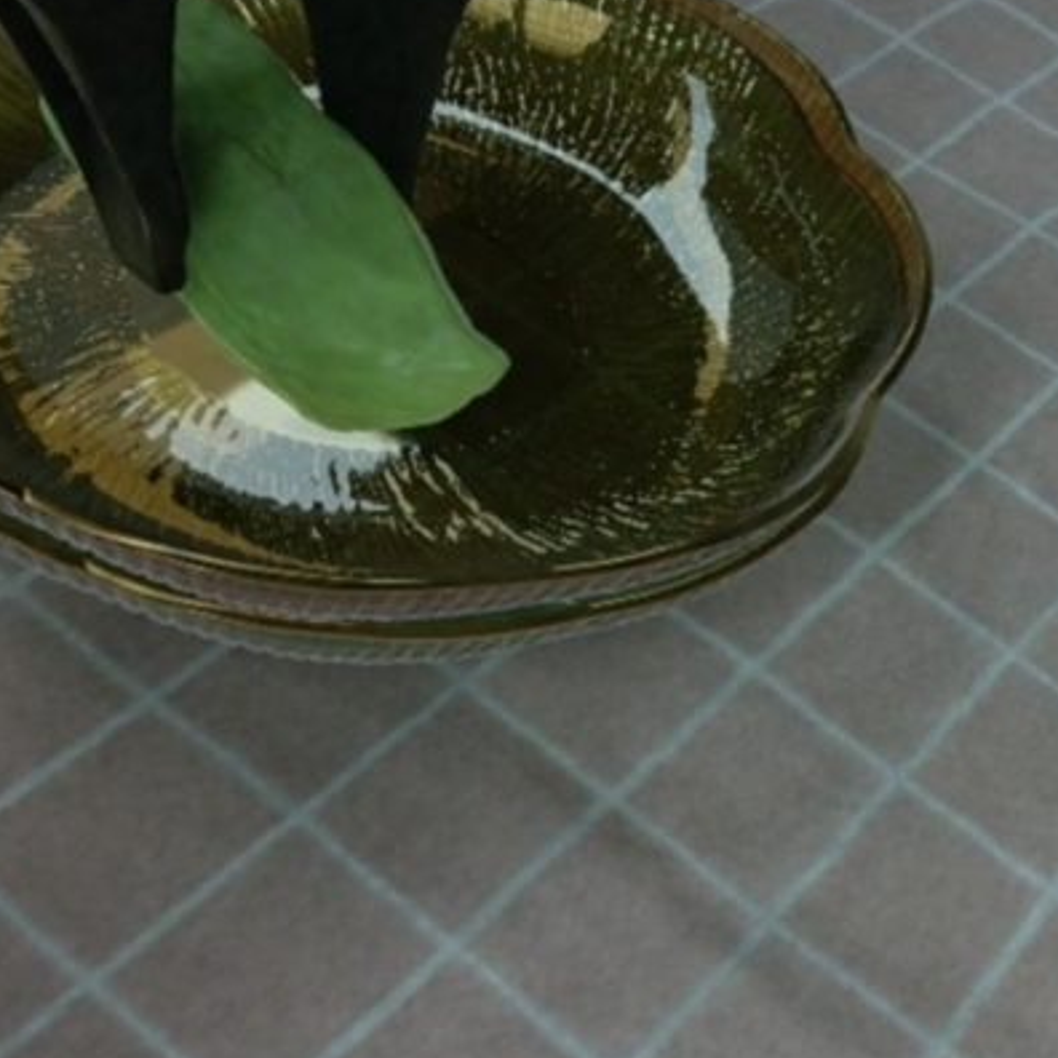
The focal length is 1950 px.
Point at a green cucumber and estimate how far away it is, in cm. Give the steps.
Pixel: (335, 297)
Edge pixels: (188, 307), (373, 159)
Size in pixels = √((373 − 188)² + (307 − 159)²) = 237 px
Physical size ≈ 4.6 cm
Depth = focal length × physical size / size in pixels = 1950 × 4.6 / 237 = 37.8 cm
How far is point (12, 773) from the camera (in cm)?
35.9
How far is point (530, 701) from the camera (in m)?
0.40
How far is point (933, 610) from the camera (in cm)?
44.2
